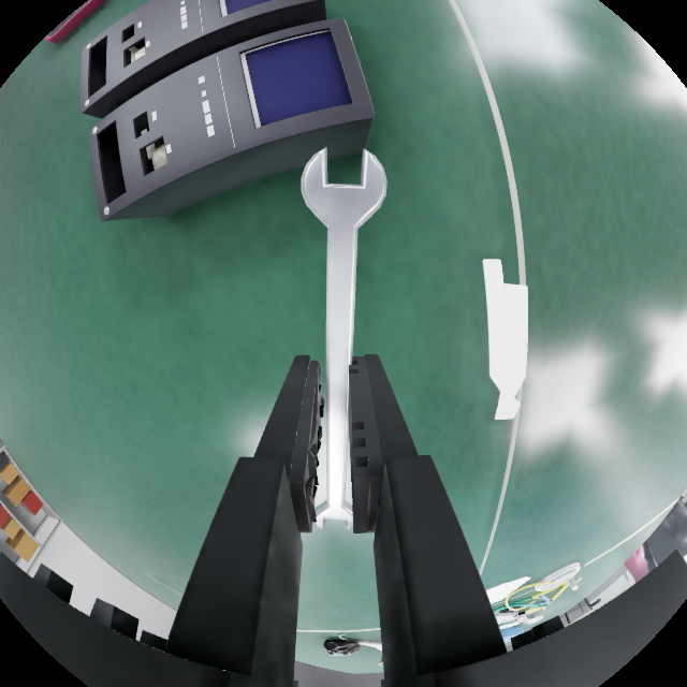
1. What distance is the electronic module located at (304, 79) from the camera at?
0.060 metres.
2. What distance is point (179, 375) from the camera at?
0.146 metres.
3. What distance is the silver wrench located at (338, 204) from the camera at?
0.052 metres.
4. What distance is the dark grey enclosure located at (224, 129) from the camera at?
0.064 metres.
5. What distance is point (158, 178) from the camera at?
0.068 metres.
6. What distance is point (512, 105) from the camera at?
0.089 metres.
